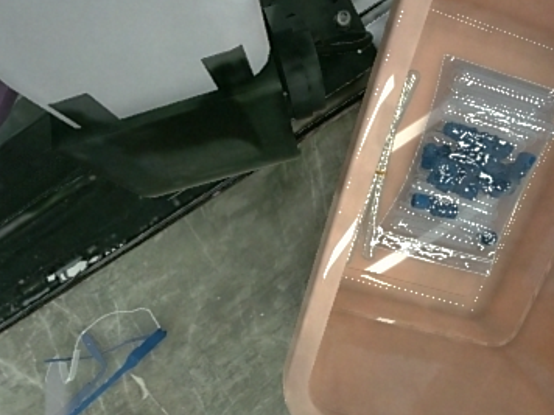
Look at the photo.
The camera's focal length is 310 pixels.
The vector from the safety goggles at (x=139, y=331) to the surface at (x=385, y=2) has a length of 34.7 cm.
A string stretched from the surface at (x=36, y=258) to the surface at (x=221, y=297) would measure 16.9 cm.
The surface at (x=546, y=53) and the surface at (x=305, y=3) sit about 19.5 cm from each other.
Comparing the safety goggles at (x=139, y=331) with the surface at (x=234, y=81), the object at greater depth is the safety goggles at (x=139, y=331).
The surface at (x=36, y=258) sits 29.7 cm from the camera.
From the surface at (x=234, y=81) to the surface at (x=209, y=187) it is 19.5 cm.
